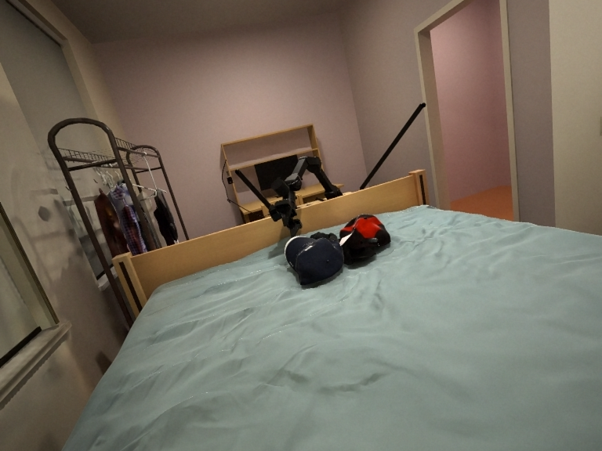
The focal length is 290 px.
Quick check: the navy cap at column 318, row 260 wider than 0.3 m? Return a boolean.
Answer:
False
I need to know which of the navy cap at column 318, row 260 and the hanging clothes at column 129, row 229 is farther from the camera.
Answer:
It's the hanging clothes.
